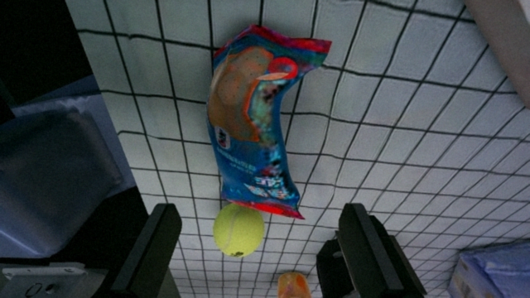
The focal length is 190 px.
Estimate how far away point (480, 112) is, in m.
0.20
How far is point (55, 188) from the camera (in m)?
0.32
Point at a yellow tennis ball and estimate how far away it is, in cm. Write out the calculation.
Position in the image: (244, 226)
Endpoints: (213, 224), (262, 238)
Apparent size = sqrt((262 - 213)**2 + (238 - 224)**2) = 51 px
True size ~ 6.3 cm
Distance = focal length * true size / apparent size = 190 * 6.3 / 51 = 23.5 cm
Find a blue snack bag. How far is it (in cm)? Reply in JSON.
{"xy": [267, 76], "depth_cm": 12.9}
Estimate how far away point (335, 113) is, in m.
0.20
